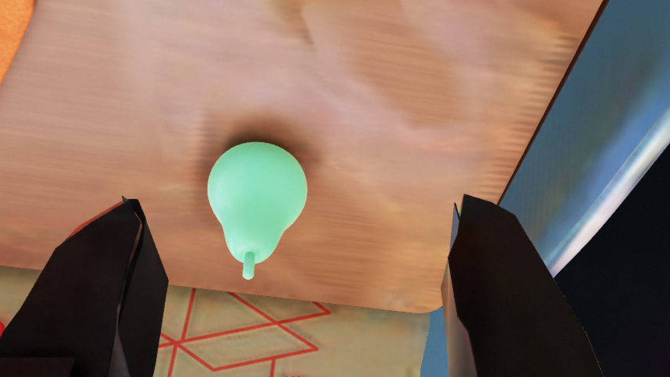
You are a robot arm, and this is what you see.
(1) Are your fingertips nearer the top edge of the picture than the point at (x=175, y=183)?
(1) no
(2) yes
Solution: 1
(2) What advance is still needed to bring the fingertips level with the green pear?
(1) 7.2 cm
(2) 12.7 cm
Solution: 2
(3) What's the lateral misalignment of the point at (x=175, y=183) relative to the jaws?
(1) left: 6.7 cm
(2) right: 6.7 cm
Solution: 1
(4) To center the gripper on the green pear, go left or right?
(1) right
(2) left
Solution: 2
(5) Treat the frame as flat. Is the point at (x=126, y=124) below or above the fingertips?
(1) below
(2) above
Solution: 2
